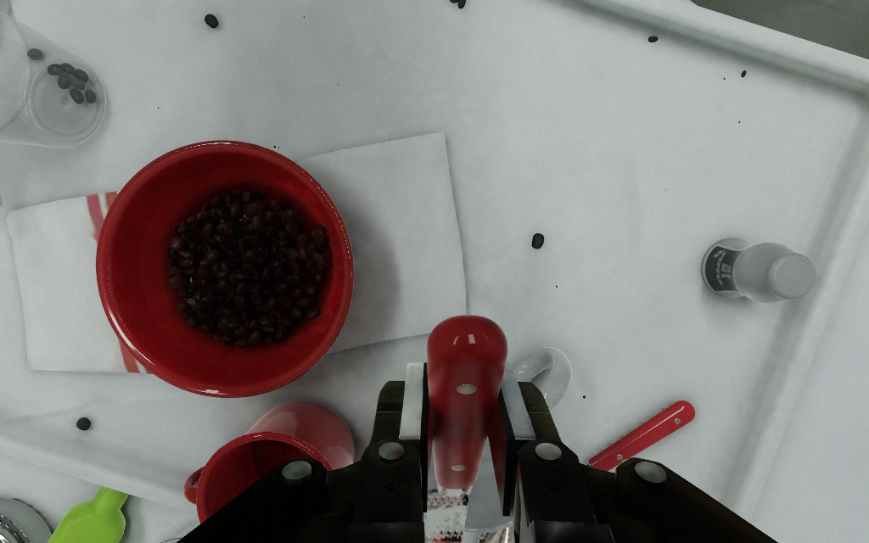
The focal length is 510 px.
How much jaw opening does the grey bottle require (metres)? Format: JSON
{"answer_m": 0.038}
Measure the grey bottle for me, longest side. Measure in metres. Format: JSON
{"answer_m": 0.075}
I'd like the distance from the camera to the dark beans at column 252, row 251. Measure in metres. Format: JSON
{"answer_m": 0.355}
